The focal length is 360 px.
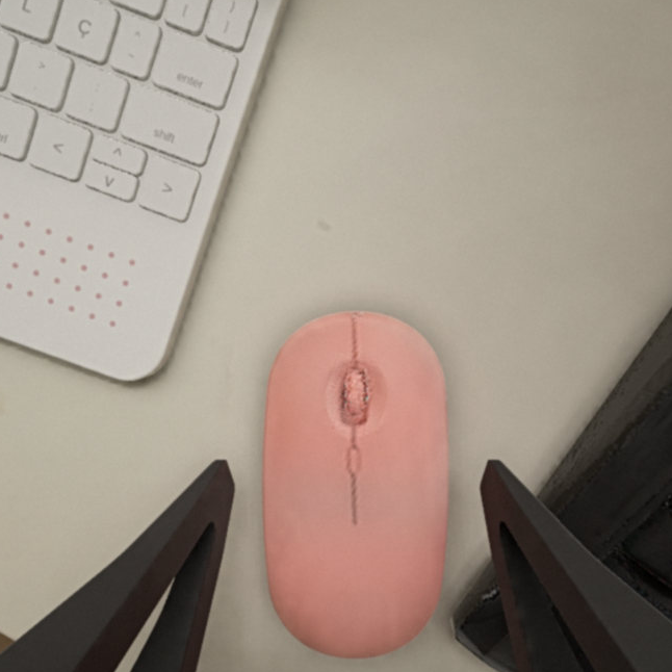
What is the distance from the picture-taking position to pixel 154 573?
6.9 centimetres

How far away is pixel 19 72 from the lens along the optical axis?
116 mm

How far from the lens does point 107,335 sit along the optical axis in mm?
122

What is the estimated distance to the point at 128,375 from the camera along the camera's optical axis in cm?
12.3

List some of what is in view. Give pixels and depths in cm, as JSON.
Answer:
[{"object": "pink mouse", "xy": [355, 383], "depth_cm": 10.3}]

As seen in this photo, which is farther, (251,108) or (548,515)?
(251,108)

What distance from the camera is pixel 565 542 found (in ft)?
0.219

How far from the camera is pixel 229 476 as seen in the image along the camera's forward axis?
0.104 meters

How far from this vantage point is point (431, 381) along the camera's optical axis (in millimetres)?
106

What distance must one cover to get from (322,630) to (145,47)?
0.187 m

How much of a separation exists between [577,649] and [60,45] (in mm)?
231

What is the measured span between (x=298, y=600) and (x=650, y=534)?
0.336 ft

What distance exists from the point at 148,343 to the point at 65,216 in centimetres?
4.8

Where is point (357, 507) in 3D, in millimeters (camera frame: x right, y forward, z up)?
(7, 102, -49)

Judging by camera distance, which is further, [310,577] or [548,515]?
[310,577]

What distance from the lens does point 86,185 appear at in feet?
0.387

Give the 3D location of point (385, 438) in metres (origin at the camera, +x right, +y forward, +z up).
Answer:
(0.015, 0.102, -0.030)
